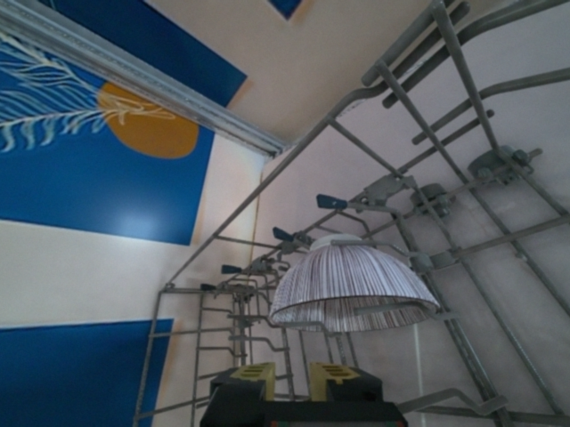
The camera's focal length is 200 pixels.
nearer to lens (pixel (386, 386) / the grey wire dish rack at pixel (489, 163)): The grey wire dish rack at pixel (489, 163).
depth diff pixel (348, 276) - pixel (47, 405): -5.8 inches.
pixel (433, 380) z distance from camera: 6.7 inches.
